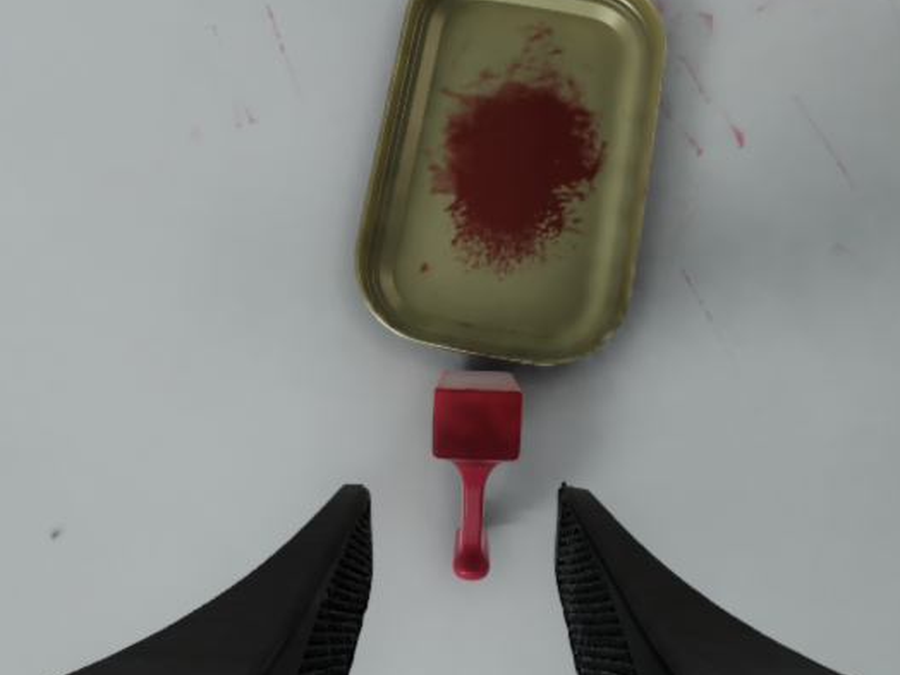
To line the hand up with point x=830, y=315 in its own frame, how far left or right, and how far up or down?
The alignment correction needed for point x=830, y=315 in the end effector's frame is 0.119 m right and 0.027 m up.
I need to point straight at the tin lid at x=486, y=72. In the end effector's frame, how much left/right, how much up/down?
The gripper should go 0.008 m right and 0.104 m up.
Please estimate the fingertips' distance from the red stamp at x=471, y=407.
Something like 0.027 m.
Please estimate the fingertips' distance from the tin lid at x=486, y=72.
Something like 0.149 m.
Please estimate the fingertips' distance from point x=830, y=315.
Something like 0.142 m.
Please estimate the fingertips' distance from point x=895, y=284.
Something like 0.165 m.
